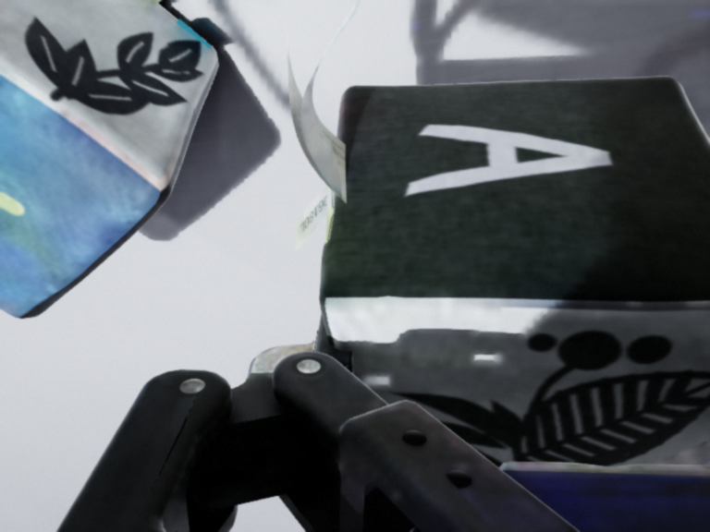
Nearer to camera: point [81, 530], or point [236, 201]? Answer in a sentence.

Point [81, 530] is closer to the camera.

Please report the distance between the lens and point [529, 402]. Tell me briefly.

Looks like 134 millimetres.

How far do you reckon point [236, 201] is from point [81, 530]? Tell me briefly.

Just about 213 millimetres.

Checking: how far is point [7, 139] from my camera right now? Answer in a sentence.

I'd estimate 175 millimetres.

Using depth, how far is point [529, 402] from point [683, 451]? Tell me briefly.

Straight line: 36 millimetres.

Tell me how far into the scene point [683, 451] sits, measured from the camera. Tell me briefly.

Close to 142 millimetres.

